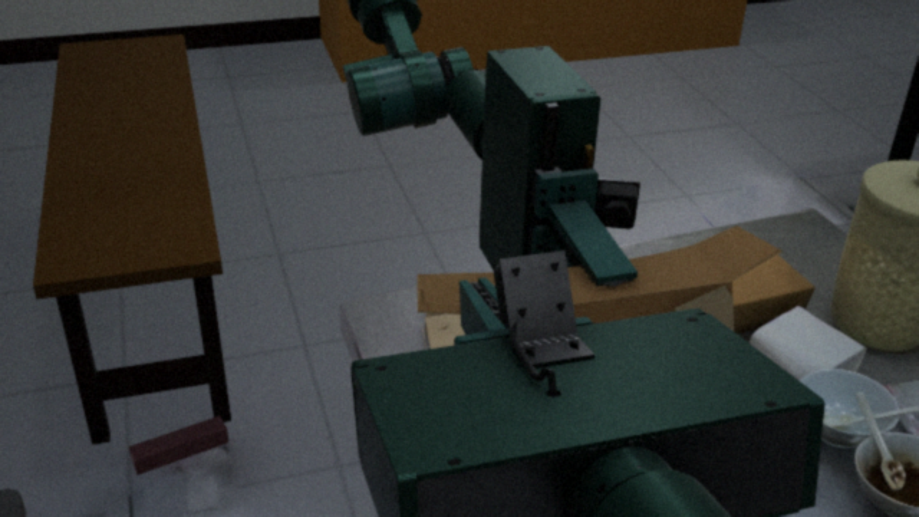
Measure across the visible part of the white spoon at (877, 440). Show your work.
Real size: about 9.4 cm
Edges: (855, 396), (901, 488)
Apparent size = sqrt((901 - 855)^2 + (488 - 396)^2) = 103 px
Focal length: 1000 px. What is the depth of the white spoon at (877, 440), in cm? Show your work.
Distance from the camera = focal length * real size / apparent size = 1000 * 9.4 / 103 = 91.3 cm
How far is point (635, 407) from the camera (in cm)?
34.1
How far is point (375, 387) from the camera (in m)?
0.362
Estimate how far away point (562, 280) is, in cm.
39.2
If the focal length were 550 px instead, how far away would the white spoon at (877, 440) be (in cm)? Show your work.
Distance from the camera = focal length * real size / apparent size = 550 * 9.4 / 103 = 50.2 cm
